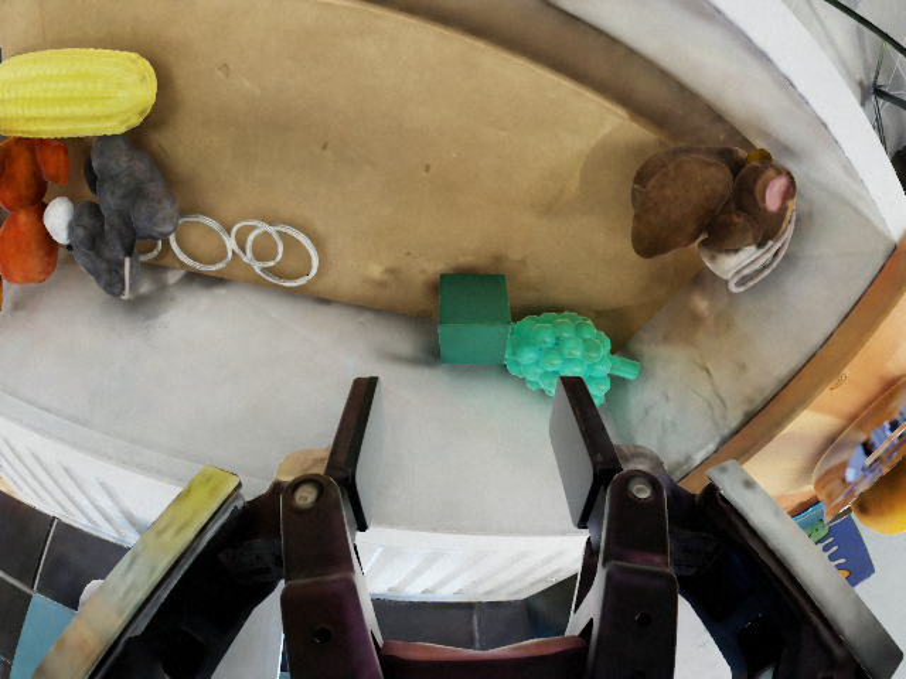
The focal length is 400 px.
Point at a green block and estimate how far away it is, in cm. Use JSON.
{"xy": [483, 333], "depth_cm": 16.3}
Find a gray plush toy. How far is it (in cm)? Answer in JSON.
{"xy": [106, 169], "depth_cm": 9.5}
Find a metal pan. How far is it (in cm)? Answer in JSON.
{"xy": [845, 466], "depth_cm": 10.9}
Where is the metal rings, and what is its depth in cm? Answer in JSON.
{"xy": [313, 270], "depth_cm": 16.5}
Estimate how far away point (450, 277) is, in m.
0.173
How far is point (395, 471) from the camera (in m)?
0.135
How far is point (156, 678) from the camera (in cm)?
3.4
